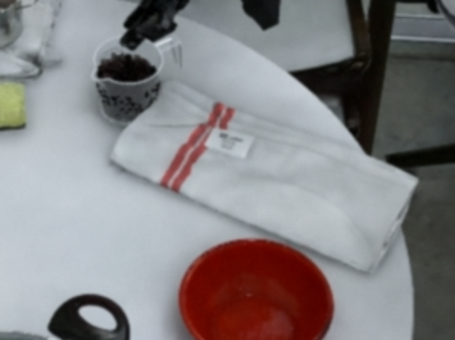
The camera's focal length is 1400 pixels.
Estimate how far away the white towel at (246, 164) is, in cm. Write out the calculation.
Actual size ≈ 33.5 cm
Endpoints: (134, 119), (399, 227)
Size in pixels = √((399 - 134)² + (227 - 119)²) = 286 px
Distance from the camera = focal length × actual size / size in pixels = 1400 × 33.5 / 286 = 164.0 cm
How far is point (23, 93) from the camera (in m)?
1.695
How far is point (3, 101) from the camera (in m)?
1.686
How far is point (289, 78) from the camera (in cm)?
176.0
